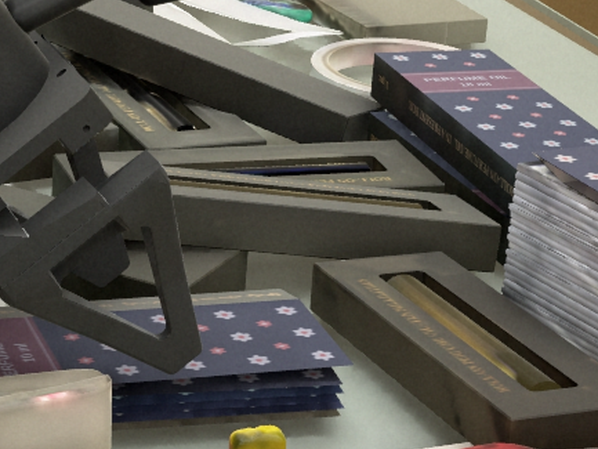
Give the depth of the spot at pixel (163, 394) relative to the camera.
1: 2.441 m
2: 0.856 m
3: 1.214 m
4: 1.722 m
2
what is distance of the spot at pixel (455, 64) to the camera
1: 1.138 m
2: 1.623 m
1
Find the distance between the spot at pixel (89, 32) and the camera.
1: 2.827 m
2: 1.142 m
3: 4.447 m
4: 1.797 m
2
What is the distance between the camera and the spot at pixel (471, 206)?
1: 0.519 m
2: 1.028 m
2
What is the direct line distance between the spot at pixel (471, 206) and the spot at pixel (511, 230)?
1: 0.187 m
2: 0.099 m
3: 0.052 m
2
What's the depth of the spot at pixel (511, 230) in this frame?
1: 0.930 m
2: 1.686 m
1
